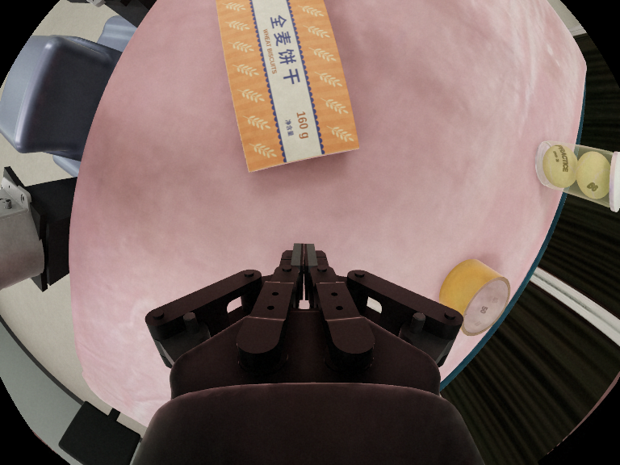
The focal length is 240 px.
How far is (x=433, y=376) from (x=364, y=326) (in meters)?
0.03

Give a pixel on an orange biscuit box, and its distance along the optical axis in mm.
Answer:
[300, 107], 162 mm

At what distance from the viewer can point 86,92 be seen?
0.795 feet

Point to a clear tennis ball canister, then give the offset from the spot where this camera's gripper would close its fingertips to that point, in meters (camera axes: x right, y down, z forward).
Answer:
(555,163), offset (0.343, -0.114, 0.033)

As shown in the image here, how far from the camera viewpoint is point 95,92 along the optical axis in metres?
0.27

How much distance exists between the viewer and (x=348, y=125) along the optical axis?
167mm

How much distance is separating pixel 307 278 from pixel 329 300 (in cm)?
4.4

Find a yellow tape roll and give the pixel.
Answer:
[473,283]

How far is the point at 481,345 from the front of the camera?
319 mm

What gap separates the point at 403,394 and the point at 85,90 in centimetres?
56.3

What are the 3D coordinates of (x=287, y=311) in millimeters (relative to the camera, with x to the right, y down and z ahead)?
(-7, 27, 76)

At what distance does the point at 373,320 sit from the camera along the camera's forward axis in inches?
4.20

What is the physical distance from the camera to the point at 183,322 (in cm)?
7.6

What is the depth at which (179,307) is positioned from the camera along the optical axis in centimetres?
8.0

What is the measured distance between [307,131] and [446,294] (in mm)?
246

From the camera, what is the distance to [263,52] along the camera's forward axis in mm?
146

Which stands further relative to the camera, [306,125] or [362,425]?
[306,125]

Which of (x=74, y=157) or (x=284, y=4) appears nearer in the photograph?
(x=284, y=4)

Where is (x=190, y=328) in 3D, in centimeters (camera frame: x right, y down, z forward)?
(-4.5, 3.6, 7.5)

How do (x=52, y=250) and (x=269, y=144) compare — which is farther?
(x=52, y=250)
